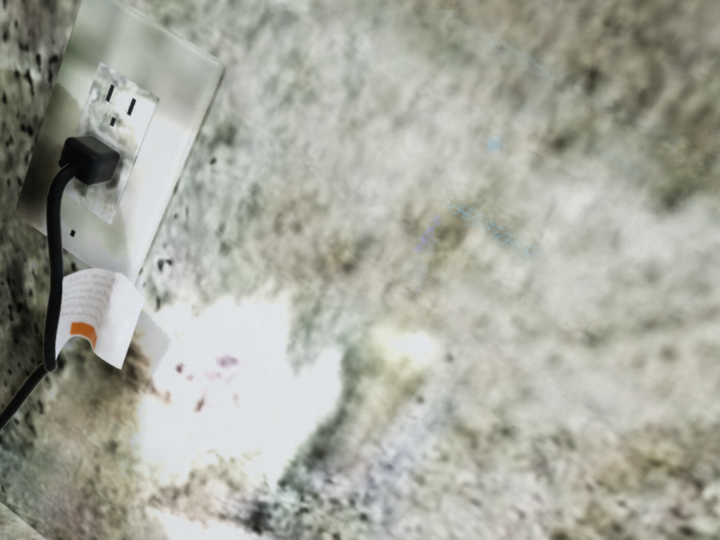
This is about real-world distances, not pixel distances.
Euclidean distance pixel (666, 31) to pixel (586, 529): 20cm
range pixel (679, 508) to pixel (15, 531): 35cm
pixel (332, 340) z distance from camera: 32cm
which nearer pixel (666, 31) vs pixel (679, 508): pixel (666, 31)
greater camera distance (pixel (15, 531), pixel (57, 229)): pixel (15, 531)
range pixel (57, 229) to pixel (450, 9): 19cm
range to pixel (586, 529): 30cm
